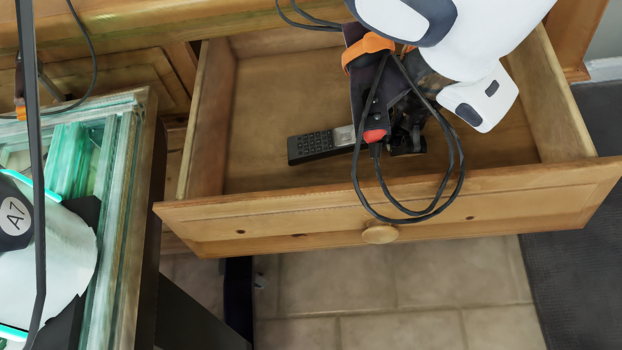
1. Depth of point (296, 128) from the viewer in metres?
0.760
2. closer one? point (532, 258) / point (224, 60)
point (224, 60)
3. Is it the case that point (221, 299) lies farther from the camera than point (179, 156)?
yes
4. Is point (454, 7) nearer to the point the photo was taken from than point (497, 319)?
yes
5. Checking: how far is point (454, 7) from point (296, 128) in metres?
0.411
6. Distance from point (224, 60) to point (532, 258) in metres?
0.923
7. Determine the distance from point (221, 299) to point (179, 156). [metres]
0.501
